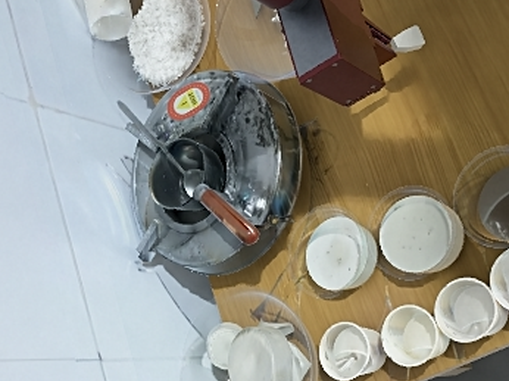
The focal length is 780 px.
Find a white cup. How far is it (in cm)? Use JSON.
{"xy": [464, 299], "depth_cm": 80.5}
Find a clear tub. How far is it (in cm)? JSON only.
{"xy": [415, 244], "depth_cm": 81.7}
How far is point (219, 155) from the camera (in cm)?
96.8
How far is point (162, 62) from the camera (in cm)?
107.2
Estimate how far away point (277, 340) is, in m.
0.858
